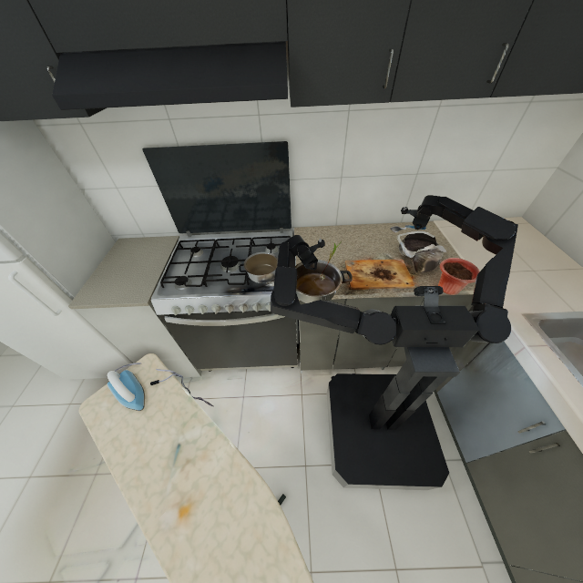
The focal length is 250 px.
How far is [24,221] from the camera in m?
1.115

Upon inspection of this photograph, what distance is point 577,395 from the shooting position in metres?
0.892

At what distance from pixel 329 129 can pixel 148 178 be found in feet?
3.394

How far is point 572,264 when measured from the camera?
1.342 m

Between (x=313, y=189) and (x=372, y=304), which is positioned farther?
(x=313, y=189)

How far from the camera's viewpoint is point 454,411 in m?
1.559

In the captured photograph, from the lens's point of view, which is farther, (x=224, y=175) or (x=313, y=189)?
(x=313, y=189)

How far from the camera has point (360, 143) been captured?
4.299 feet

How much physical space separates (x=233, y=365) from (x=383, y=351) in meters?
1.076

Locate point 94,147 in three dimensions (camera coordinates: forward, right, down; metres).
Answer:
(1.291, -1.025, -0.750)

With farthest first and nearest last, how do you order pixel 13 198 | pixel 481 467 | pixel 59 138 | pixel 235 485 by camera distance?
1. pixel 481 467
2. pixel 59 138
3. pixel 13 198
4. pixel 235 485

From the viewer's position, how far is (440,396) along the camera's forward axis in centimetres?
170.2

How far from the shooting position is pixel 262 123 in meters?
1.233

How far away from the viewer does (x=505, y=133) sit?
129.3 cm

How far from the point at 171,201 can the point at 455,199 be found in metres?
1.752

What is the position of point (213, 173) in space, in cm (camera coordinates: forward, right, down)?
(137.3, -43.0, -65.2)

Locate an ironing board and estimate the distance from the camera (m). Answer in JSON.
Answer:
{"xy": [195, 494], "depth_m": 0.854}

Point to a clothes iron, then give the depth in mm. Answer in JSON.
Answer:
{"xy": [119, 383], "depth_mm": 997}

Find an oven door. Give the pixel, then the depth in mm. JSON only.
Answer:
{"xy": [203, 337], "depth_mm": 1540}

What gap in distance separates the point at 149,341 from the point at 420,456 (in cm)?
173.5
